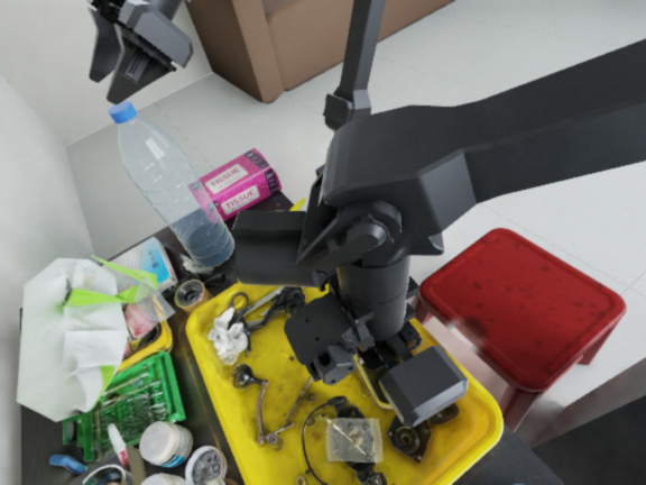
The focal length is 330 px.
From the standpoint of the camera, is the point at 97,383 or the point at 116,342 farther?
the point at 116,342

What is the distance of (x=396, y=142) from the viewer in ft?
0.575

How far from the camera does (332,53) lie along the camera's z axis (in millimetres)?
1932

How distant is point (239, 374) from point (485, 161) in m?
0.410

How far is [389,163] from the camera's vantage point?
167mm

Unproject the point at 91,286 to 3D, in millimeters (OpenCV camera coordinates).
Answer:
(-398, 76, 537)

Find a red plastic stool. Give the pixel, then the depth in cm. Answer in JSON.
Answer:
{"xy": [534, 325], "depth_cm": 64.6}

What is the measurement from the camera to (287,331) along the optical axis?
30.0 cm

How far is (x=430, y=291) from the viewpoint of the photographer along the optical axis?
2.348 ft

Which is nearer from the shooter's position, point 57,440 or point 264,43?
point 57,440

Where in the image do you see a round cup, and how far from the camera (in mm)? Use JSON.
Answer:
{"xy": [113, 467], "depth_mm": 401}

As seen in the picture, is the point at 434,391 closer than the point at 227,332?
Yes

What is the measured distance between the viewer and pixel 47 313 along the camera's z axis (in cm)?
49.7

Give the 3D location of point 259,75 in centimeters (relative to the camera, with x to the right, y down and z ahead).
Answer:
(-33.9, -87.4, 172.1)

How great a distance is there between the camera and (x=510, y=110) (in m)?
0.161

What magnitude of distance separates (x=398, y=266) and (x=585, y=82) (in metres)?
0.131

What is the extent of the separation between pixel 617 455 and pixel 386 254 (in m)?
0.565

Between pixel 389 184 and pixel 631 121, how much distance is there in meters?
0.093

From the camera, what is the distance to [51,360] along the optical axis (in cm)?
43.6
